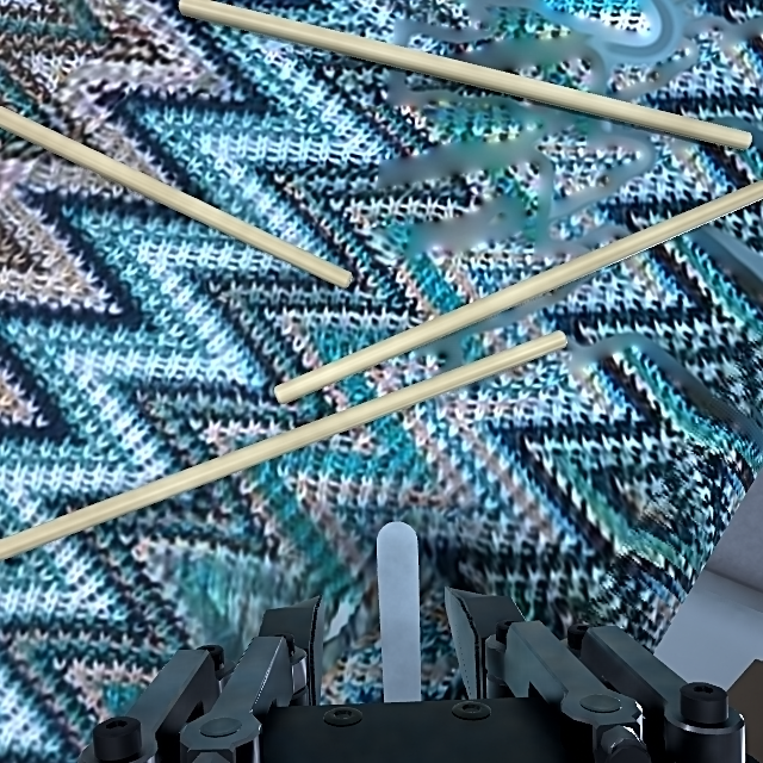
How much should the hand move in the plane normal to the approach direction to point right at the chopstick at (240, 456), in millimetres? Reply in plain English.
43 mm to the left and 33 mm up, then it's aligned.
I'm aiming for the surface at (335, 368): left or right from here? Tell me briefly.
For the surface at (335, 368), it's left.
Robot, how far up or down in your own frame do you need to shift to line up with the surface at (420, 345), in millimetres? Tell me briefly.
Moving 67 mm up aligns it.
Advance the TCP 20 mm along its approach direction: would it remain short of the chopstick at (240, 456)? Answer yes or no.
Yes.
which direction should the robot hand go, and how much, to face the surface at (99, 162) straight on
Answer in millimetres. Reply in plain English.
Needs 91 mm to the left and 127 mm up to point at the surface at (99, 162).
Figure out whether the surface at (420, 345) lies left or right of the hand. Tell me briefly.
It's right for the surface at (420, 345).
